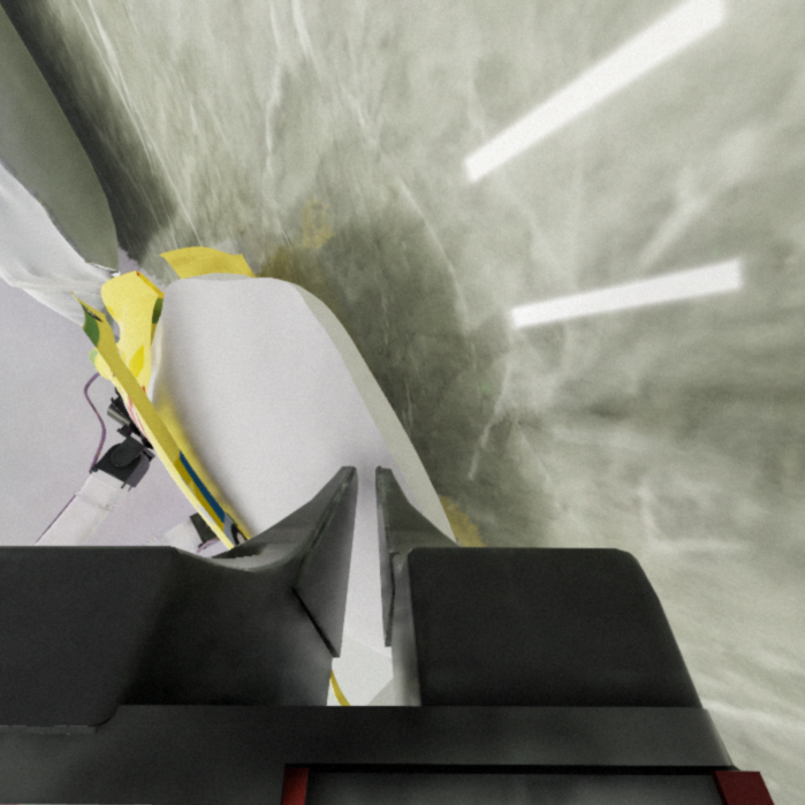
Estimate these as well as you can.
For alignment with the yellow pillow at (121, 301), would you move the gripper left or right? Left.
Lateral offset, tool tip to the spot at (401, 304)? 0.5 inches to the right.
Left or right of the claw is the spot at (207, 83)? Left.
